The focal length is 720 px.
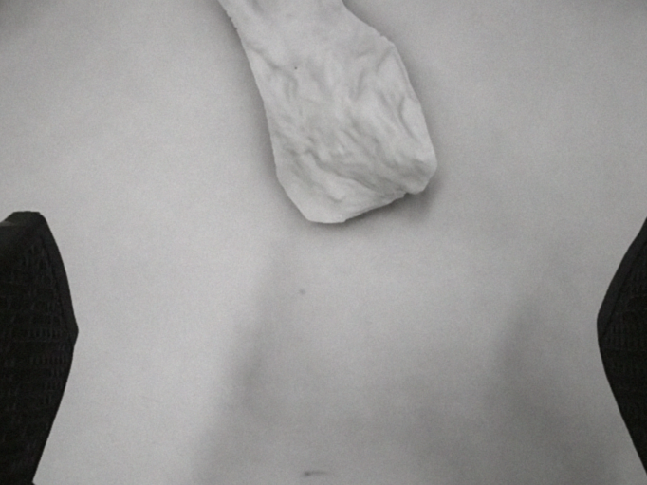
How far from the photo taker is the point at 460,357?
22.3 cm

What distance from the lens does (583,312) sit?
222 mm

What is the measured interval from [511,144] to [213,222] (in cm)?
9.2

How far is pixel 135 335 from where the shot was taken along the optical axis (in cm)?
21.9

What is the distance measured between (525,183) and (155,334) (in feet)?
0.397

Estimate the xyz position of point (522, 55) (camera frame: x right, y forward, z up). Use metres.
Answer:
(0.058, 0.211, 0.055)

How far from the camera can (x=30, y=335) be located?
0.281 feet

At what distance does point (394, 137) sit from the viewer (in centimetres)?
17.7

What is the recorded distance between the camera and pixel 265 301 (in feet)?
0.717

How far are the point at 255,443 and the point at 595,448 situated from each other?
0.351 feet

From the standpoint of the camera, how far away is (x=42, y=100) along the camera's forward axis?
0.208m

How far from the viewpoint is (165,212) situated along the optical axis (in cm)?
21.4

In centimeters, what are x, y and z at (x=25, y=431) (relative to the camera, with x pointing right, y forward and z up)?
(-3.6, 8.6, -2.3)

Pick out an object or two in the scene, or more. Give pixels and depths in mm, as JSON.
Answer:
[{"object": "white crumpled tissue", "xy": [346, 116], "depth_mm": 185}]

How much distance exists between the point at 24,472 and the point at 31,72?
0.152m

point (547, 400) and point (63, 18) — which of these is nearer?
point (63, 18)
